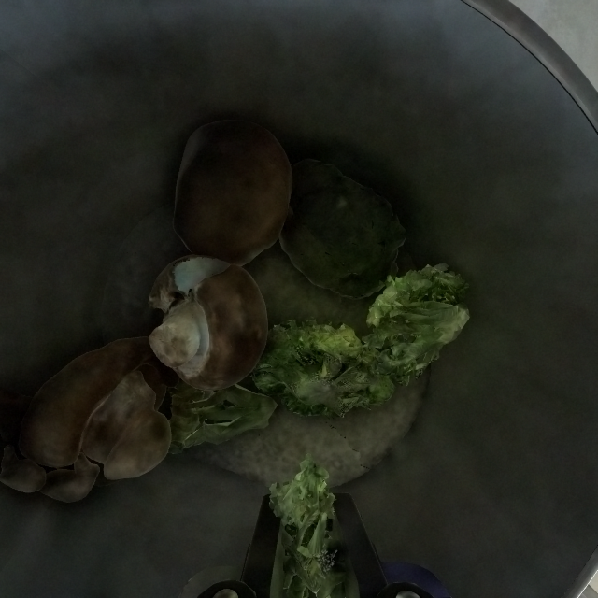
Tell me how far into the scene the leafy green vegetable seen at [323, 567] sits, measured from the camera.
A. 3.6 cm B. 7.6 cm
B
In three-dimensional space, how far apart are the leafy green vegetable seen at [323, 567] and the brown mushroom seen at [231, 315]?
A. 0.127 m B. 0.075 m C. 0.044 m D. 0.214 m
B
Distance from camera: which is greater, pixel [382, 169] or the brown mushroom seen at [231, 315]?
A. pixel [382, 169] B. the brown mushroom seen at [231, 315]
A
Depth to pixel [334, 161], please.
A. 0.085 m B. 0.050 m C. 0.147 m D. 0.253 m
C
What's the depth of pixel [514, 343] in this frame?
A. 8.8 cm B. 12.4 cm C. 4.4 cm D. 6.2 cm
B
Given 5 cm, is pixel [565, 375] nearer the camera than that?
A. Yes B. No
B
